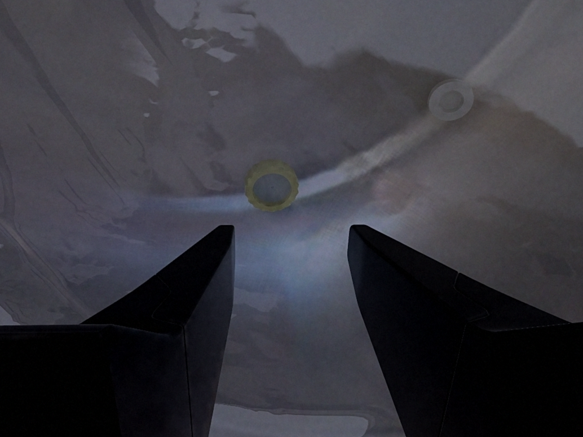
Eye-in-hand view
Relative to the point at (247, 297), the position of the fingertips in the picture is higher.
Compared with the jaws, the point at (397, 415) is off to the right.
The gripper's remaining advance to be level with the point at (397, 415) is 0.5 cm.
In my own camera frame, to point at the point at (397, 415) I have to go down.
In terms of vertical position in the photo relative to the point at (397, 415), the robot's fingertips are further up.
